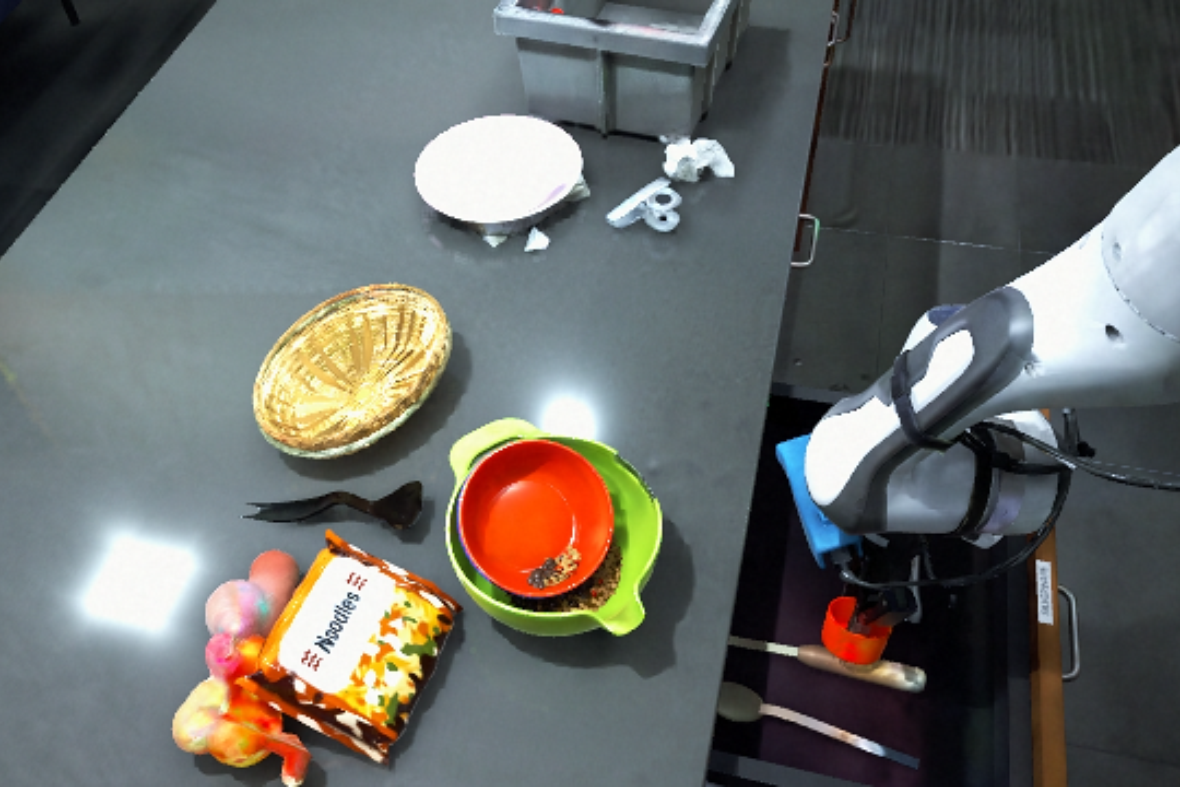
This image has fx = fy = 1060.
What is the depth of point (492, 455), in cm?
94.2
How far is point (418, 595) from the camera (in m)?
0.92
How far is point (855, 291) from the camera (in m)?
2.45
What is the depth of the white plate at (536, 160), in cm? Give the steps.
Physical span ≈ 20.9 cm
Edges: (415, 169), (581, 169)
Apparent span = 581 - 415 = 166 px
Depth = focal length * physical span / apparent span = 1060 * 20.9 / 166 = 133.5 cm
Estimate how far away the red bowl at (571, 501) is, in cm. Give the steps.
Physical span ≈ 13.9 cm
Edges: (536, 439), (536, 596)
Apparent span = 596 - 439 = 157 px
Depth = focal length * physical span / apparent span = 1060 * 13.9 / 157 = 93.8 cm
